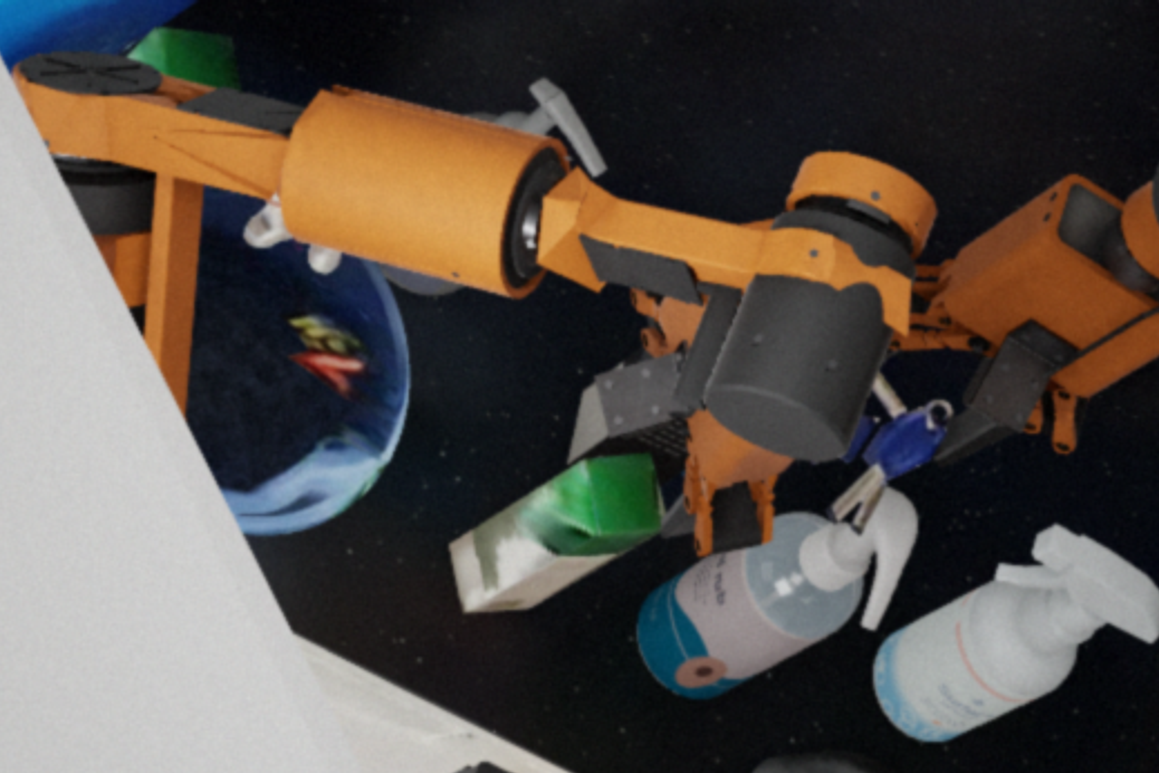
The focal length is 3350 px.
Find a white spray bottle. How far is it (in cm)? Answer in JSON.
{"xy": [976, 646], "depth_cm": 174.3}
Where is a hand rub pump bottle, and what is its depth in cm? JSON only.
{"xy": [722, 631], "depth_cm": 169.5}
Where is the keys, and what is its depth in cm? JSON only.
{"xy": [901, 452], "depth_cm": 157.5}
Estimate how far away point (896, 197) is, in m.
1.163
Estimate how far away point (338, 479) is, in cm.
162.1
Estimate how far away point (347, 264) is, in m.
1.604
